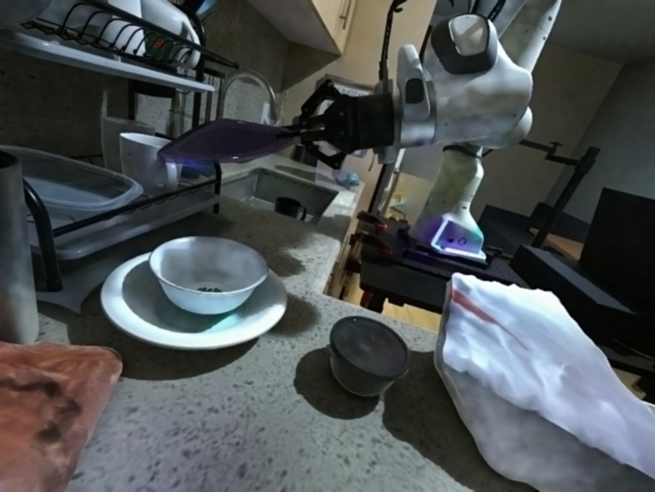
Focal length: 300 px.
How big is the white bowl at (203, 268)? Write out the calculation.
Actual size: about 13.4 cm
Edges: (154, 275), (266, 275)
Apparent size = 266 - 154 = 112 px
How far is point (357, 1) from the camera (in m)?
1.45
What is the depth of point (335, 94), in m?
0.43
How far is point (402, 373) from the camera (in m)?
0.34
